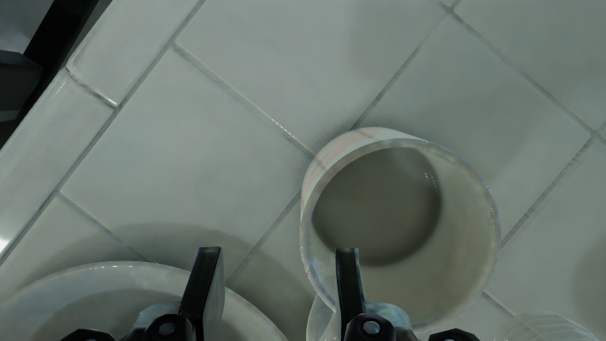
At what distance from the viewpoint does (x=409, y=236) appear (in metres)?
0.333

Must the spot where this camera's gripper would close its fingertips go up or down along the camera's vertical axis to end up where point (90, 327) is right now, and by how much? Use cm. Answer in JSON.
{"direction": "down", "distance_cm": 5.9}

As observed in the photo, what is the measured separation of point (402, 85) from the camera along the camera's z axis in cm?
33.0

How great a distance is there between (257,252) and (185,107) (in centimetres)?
9.4

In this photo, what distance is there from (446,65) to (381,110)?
4.4cm

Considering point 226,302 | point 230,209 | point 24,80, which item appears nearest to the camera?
point 226,302

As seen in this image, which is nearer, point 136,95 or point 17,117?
point 136,95

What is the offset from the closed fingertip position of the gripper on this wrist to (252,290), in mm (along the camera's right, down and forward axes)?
(-21, 38, 153)

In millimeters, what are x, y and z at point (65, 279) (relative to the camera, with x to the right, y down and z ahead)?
(-128, 59, 312)

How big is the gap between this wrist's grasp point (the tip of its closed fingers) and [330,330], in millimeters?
78

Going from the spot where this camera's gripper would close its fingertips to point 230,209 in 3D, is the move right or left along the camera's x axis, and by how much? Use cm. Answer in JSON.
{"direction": "left", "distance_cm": 3.4}

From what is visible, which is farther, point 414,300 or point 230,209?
point 230,209

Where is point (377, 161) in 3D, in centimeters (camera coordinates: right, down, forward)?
(4.2, -0.5, 32.8)

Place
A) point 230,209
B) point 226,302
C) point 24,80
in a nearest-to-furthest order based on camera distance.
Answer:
point 226,302 < point 230,209 < point 24,80

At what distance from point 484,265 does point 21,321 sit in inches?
9.93

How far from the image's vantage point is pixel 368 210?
33.1 centimetres

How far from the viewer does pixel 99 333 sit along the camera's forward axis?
0.144m

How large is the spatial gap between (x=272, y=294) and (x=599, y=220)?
0.197 metres

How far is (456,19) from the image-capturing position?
326mm

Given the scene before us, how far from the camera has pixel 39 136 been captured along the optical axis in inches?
13.04

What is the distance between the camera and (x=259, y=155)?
33.5 centimetres

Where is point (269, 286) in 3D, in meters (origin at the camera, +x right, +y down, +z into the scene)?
(-0.020, 0.069, 0.345)

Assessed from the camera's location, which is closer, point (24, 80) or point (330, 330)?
point (330, 330)

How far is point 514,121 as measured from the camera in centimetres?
33.3

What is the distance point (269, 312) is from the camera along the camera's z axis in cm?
34.7

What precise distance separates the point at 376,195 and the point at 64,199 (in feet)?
0.599

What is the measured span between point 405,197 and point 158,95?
0.501 ft
